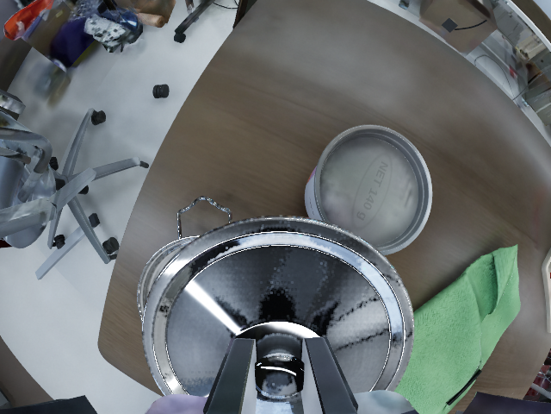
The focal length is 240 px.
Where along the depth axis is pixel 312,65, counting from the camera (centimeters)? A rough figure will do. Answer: 17 cm
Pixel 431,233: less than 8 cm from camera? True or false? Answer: false
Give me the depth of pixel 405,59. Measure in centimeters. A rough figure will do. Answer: 17 cm
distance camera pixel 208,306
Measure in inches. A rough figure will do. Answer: 3 in
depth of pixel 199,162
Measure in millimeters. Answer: 167 mm
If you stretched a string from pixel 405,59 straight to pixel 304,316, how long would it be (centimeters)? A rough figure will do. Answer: 23 cm
